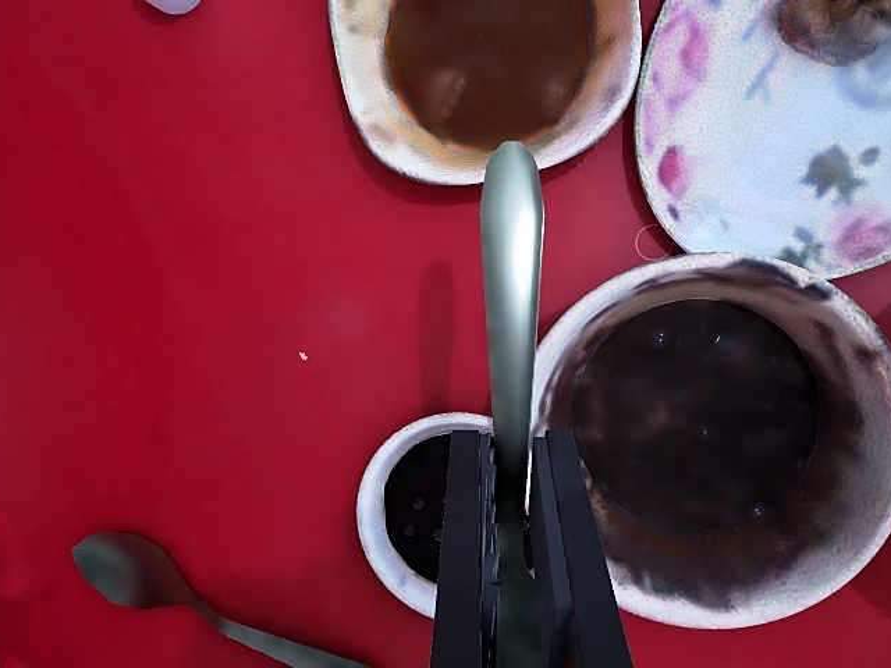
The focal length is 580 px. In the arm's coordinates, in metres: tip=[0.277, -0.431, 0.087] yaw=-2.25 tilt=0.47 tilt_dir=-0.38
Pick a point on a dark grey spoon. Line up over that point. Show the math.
Dark grey spoon: at (100, 554)
Going straight down, the gripper lands at: (523, 422)
Gap right in the image ≈ -0.202 m
Gap up in the image ≈ -0.082 m
Image right, in the arm's axes = (cos(yaw), sin(yaw)) = (cos(-2.25), sin(-2.25)) = (-0.628, -0.778)
Image up, in the arm's axes = (-sin(yaw), cos(yaw)) = (0.778, -0.628)
Move = gap right × image right + gap up × image up = -0.202 × (-0.628, -0.778) + (-0.082) × (0.778, -0.628) = (0.063, 0.209) m
Target = tip + move = (0.277, -0.431) + (0.063, 0.209) = (0.340, -0.222) m
Distance to move = √(0.063² + 0.209²) = 0.218 m
Lined up to begin with (within 0.02 m)? 0.218 ≥ 0.02, so no
